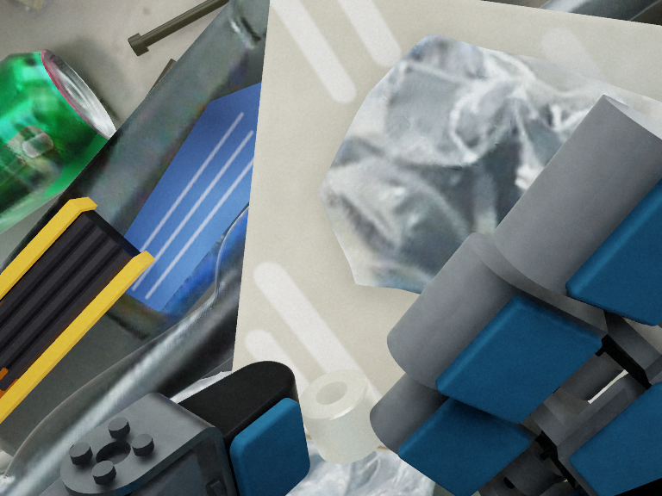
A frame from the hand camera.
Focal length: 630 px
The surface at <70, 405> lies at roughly 253mm from the camera.
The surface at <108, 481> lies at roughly 110mm from the camera.
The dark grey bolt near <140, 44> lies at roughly 318mm from the camera.
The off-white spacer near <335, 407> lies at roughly 143mm from the camera.
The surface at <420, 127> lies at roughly 163mm from the camera.
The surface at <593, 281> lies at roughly 85mm from the camera.
